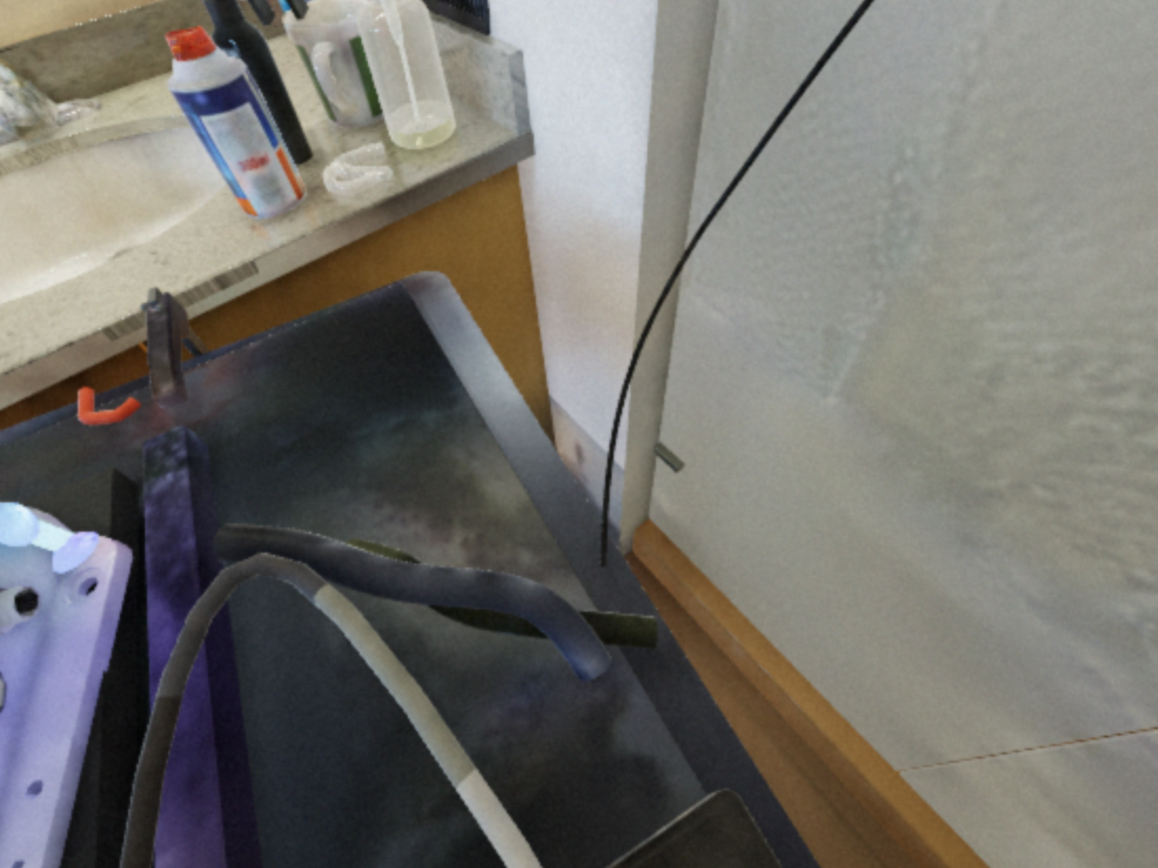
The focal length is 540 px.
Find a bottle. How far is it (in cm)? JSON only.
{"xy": [276, 188], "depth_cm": 51.4}
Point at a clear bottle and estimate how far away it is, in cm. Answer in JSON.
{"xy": [415, 108], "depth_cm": 55.5}
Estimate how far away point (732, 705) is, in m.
0.999
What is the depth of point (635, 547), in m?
1.153
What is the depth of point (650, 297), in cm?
61.3
